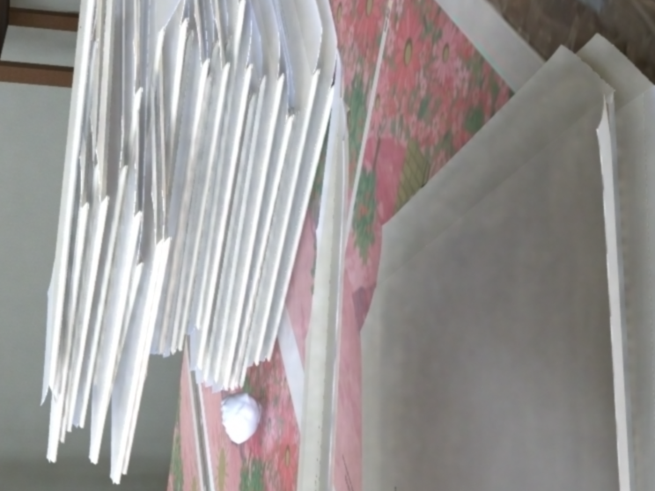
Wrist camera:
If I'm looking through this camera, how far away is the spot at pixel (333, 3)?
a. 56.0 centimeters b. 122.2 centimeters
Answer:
a
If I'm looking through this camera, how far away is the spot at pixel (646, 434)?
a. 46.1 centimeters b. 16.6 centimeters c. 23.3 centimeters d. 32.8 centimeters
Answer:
c
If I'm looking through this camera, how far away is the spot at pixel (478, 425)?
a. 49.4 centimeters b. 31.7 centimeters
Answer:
b
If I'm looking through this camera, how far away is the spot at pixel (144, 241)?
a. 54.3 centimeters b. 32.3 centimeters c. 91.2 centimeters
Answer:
a
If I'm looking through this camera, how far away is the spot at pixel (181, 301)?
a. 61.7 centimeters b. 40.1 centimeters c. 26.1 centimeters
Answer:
a
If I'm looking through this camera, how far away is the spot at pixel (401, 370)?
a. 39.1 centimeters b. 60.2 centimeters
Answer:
a
